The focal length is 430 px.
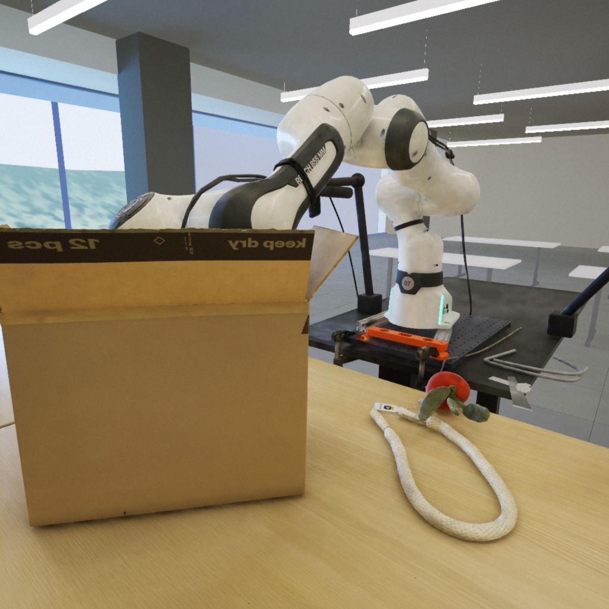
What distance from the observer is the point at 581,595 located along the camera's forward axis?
0.439 metres

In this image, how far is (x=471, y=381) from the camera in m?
0.890

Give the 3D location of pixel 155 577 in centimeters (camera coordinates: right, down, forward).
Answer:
(-15.5, 28.5, 45.3)

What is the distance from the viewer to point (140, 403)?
506 millimetres

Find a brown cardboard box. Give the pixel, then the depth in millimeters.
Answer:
(177, 357), 503 millimeters

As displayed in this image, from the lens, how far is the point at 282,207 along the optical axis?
0.509 meters

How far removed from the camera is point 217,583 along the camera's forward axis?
0.448 m

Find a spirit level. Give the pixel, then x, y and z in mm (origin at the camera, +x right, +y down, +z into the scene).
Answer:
[382, 333], at (193, 71, 1070)

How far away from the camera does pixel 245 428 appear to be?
21.21 inches

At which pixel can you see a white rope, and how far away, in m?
[458, 531], 0.507 m

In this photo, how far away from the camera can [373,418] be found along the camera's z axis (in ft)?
2.525

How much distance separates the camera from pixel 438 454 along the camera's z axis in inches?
26.74

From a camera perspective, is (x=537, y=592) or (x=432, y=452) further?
(x=432, y=452)

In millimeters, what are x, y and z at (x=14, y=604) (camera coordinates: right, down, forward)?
(-281, 291, 422)

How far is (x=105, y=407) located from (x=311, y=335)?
720 mm

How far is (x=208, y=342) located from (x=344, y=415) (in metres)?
0.380

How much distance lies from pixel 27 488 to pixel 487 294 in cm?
161.4

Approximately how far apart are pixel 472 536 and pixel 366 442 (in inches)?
9.11

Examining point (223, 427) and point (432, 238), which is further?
point (432, 238)

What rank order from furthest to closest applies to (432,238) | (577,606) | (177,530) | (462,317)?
(462,317)
(432,238)
(177,530)
(577,606)
